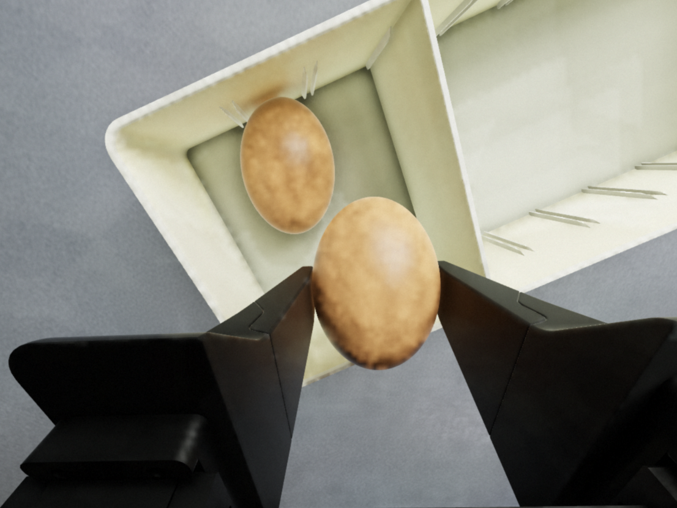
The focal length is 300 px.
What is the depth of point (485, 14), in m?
0.146
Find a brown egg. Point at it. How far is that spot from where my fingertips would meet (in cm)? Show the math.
Where the fingertips would meet: pixel (369, 276), depth ≈ 11.2 cm
Brown egg: pixel (394, 255), depth ≈ 8.2 cm
Forward = object depth - fingertip depth = 8.2 - 11.2 = -3.0 cm
Right of the fingertips ≈ 0.4 cm
Down from the fingertips ≈ -0.5 cm
Total distance = √(forward² + right² + down²) = √((-3.0)² + 0.4² + (-0.5)²) = 3.1 cm
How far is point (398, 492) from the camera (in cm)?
27.7
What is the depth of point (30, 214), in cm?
15.7
